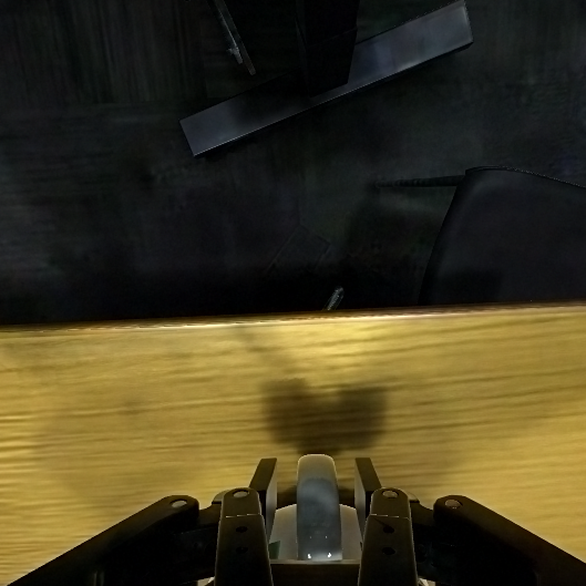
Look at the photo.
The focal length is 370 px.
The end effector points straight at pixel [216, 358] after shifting 5.2 centimeters to the left and 5.1 centimeters up.
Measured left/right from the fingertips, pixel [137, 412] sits 9.7 centimeters to the left.
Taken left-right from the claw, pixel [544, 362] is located 12.0 centimeters to the right.
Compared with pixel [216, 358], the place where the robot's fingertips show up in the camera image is lower.
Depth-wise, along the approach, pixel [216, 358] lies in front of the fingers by 2.8 centimeters.
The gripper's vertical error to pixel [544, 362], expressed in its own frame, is 4.9 centimeters up.
